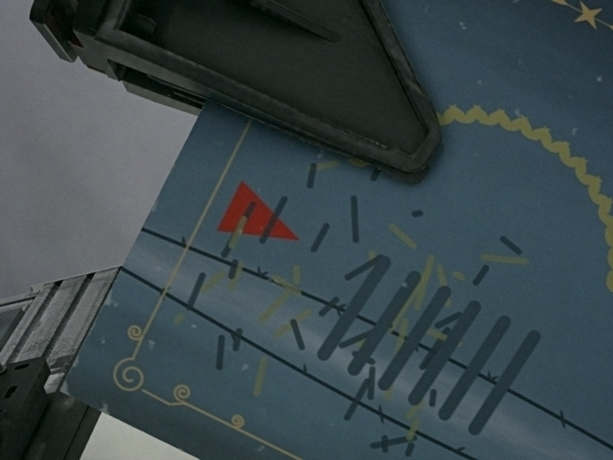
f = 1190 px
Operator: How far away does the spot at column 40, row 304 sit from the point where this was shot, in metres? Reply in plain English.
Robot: Approximately 0.998 meters.
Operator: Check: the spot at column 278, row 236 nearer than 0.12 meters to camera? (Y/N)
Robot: N
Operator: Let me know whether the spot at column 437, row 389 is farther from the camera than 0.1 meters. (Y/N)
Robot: Y
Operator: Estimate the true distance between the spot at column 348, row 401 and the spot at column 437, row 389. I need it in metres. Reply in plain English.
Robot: The distance is about 0.021 meters.
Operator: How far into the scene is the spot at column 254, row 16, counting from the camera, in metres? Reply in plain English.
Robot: It's 0.273 meters away.
